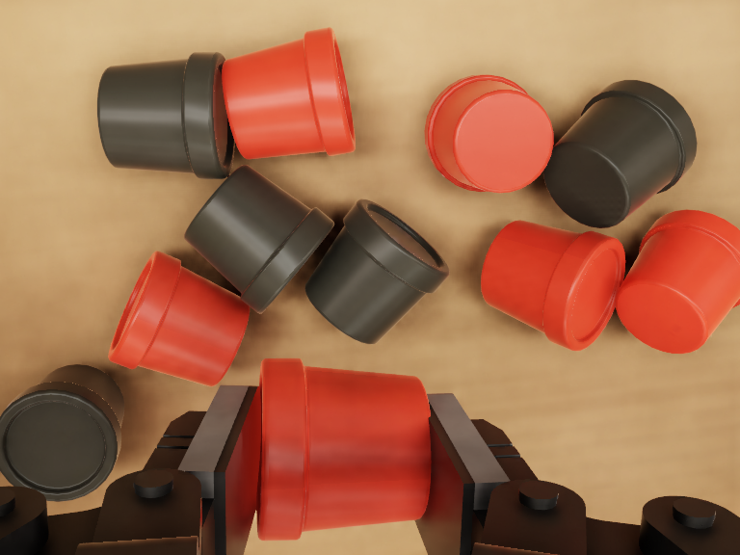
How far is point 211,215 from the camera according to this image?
0.20 metres

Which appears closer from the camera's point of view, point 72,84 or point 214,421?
point 214,421

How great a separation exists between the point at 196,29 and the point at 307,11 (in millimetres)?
29

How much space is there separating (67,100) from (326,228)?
74 mm

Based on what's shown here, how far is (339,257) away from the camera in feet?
0.70

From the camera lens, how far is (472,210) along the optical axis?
236 millimetres

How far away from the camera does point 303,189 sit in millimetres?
230

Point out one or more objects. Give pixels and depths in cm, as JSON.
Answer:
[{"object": "red tapered container", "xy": [187, 341], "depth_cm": 20.9}]

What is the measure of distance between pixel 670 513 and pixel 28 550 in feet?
0.26

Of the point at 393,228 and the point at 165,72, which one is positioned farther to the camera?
the point at 393,228

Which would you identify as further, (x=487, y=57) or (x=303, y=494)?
(x=487, y=57)

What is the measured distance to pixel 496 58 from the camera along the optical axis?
0.23 metres

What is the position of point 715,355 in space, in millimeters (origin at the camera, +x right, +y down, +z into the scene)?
(101, 23, 253)

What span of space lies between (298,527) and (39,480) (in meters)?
0.11

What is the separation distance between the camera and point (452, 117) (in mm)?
207

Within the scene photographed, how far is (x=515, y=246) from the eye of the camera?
8.54 inches

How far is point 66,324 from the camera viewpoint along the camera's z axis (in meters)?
0.23

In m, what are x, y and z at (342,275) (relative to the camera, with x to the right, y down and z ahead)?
(-0.007, -0.001, 0.212)
